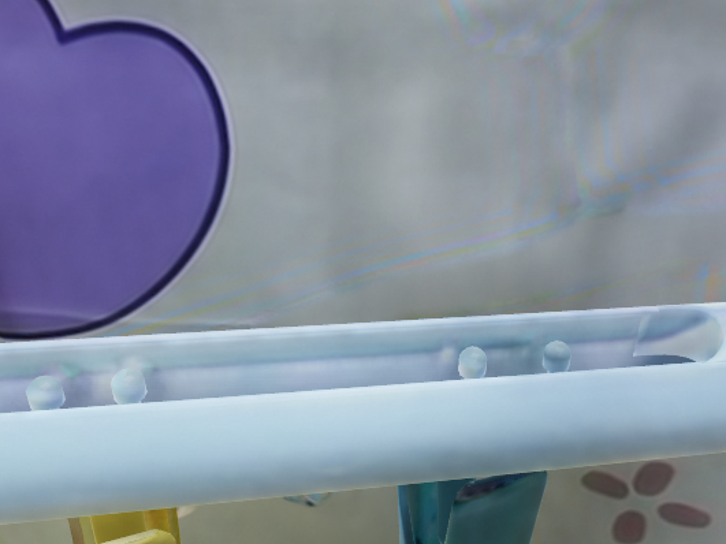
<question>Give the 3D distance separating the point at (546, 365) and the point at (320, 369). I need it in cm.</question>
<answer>3.3 cm</answer>
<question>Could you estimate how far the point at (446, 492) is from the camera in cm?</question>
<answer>10.8 cm</answer>
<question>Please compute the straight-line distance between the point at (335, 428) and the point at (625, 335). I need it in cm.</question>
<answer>5.0 cm</answer>
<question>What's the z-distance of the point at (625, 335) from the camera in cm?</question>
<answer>9.7 cm</answer>
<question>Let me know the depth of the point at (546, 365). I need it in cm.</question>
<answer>8.7 cm</answer>
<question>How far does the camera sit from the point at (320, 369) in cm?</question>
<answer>9.6 cm</answer>
